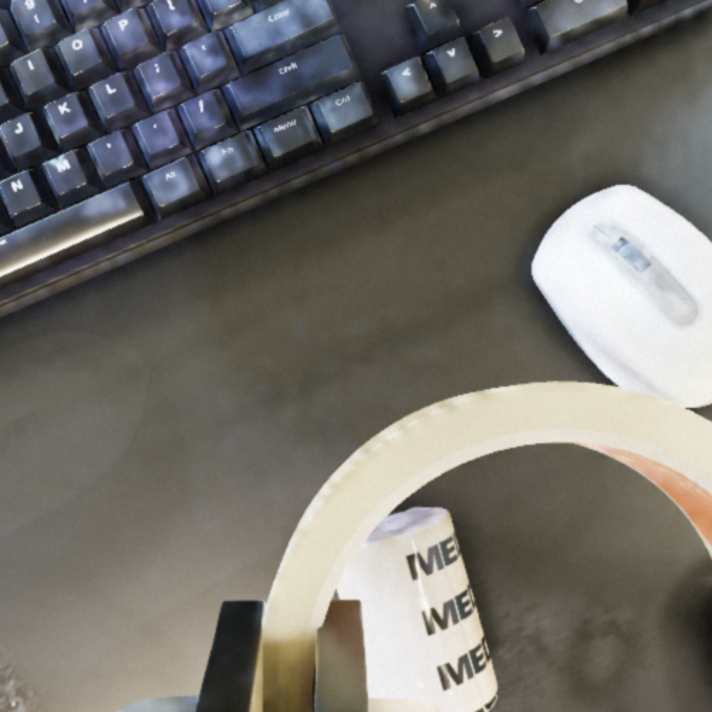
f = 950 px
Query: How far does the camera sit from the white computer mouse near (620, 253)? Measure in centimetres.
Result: It's about 37.1 cm away.
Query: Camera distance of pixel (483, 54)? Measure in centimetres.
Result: Looks like 37.4 cm.
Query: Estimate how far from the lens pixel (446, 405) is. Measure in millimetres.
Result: Roughly 144 mm from the viewpoint.
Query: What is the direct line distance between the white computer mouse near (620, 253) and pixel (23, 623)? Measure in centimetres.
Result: I'd say 28.6 cm.
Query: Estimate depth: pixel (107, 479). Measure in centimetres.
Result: Depth: 39.2 cm.
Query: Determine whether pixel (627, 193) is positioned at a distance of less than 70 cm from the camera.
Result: yes
